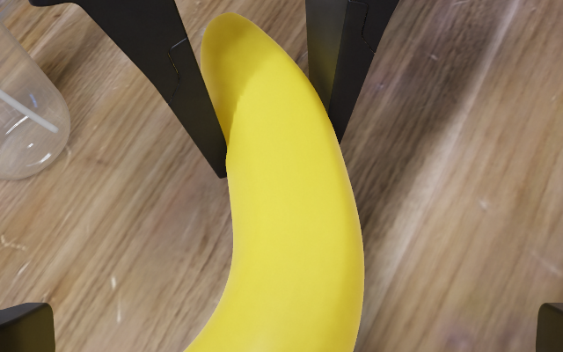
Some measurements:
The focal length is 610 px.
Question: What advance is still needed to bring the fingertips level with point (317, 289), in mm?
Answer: 28

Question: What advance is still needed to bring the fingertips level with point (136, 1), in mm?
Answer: 35

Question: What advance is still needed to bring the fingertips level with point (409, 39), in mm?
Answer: 220

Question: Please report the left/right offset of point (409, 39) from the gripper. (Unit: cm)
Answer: 6.3 right

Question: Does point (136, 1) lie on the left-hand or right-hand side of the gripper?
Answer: left

